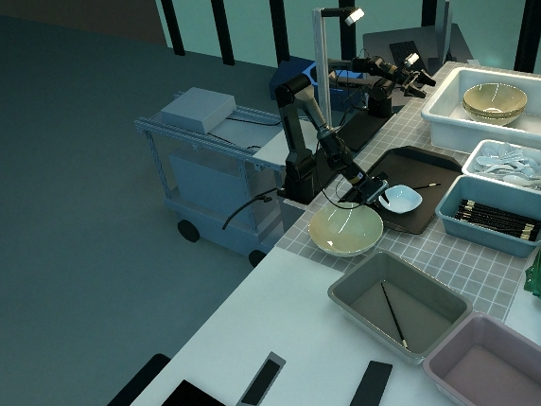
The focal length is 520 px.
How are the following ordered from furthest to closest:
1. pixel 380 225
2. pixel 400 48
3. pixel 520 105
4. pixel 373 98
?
pixel 400 48, pixel 373 98, pixel 520 105, pixel 380 225

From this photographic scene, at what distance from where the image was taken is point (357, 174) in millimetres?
1566

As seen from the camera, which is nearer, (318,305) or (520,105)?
(318,305)

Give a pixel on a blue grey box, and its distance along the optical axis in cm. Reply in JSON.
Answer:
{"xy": [452, 196], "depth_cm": 159.4}

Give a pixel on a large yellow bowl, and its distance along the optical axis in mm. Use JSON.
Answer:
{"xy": [362, 223], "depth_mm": 1604}

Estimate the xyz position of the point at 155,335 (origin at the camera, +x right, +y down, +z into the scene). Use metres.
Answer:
(-0.523, 0.603, 2.368)

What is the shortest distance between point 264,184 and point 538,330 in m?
1.40

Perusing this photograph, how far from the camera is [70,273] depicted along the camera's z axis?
276.4 cm

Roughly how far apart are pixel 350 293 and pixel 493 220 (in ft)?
1.76

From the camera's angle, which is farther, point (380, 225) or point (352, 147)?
point (352, 147)

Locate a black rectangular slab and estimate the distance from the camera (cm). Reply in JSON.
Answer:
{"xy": [366, 389], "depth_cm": 120.6}

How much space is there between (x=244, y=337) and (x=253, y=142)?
1020 mm

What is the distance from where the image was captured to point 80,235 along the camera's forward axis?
9.832 ft

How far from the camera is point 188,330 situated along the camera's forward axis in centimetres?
236.3

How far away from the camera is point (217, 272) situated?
2.62 m

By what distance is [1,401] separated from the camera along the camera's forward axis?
2.21 m

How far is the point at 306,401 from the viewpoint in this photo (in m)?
1.22

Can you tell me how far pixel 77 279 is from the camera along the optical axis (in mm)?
2718

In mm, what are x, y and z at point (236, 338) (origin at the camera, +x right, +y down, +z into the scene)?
(-89, 360, 1381)

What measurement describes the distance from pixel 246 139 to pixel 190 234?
0.78 meters
